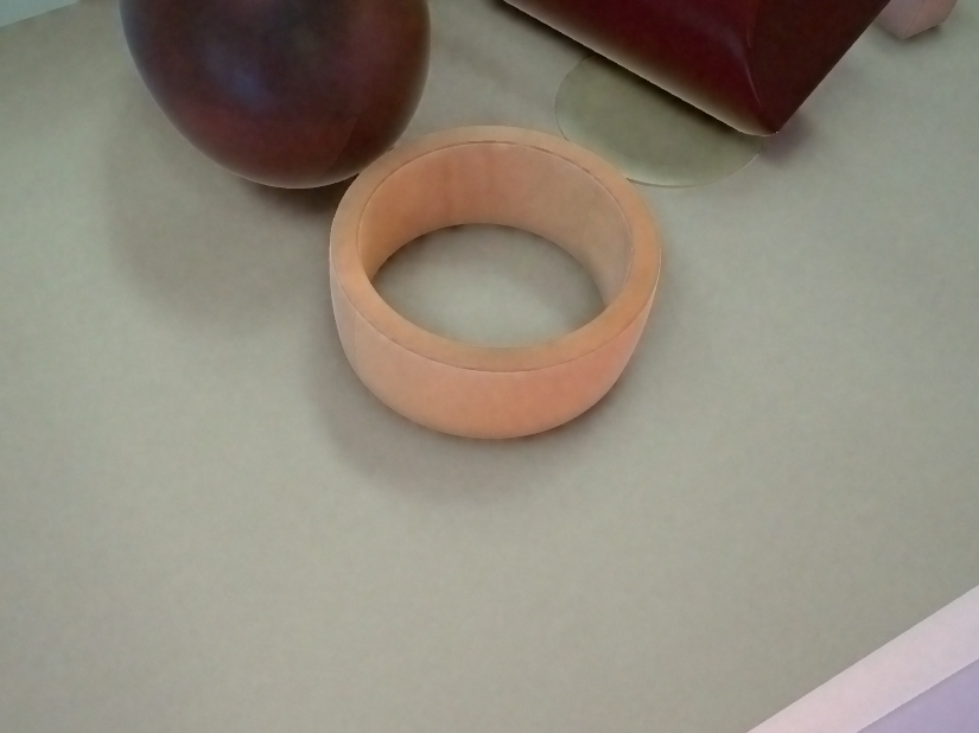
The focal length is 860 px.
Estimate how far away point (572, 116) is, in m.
0.140
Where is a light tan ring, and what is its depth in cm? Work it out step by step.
Position in the image: (415, 365)
Edges: (330, 282), (657, 282)
Size in the image = 657 - 330 = 327 px
Physical size: about 3.9 cm
Distance from the camera = focal length * physical size / size in the image = 860 * 3.9 / 327 = 10.3 cm
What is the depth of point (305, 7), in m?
0.100
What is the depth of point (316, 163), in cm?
11.2
